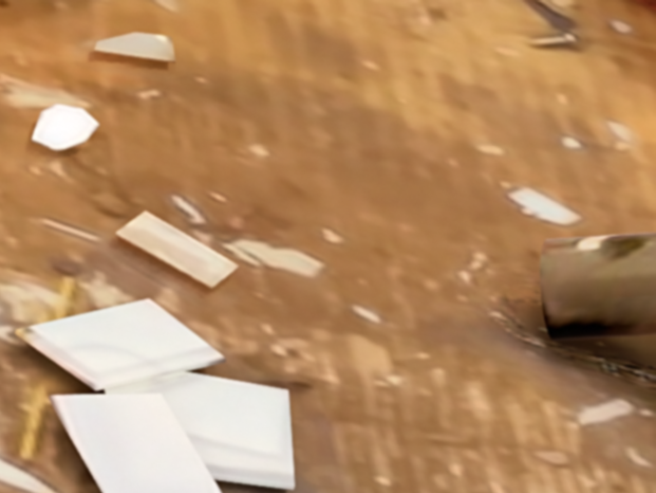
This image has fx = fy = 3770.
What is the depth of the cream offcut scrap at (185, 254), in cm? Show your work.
Actual size ≈ 1.8 cm
Opposite edges: (129, 222), (225, 277)
Apparent size = √((225 - 129)² + (277 - 222)²) = 111 px
Depth = focal length · actual size / apparent size = 3770 · 1.8 / 111 = 61.1 cm
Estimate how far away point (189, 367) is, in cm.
54.9
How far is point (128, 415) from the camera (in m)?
0.533
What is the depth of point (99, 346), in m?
0.547
